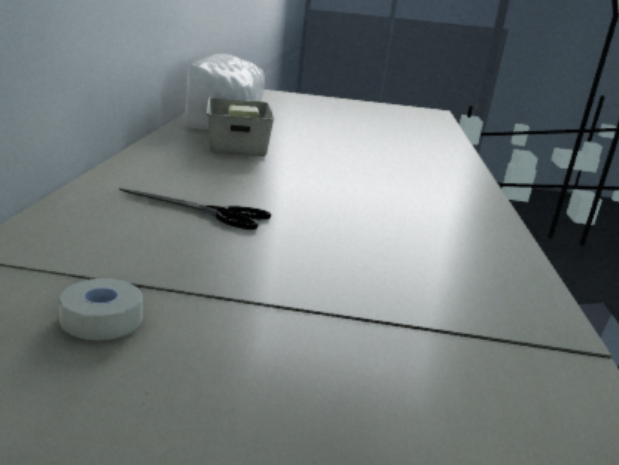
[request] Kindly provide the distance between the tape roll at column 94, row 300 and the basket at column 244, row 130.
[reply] 627mm
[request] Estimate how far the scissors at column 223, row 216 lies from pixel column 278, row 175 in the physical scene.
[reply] 267mm
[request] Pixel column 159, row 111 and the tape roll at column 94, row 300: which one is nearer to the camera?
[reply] the tape roll at column 94, row 300
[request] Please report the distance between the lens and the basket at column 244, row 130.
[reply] 1130mm
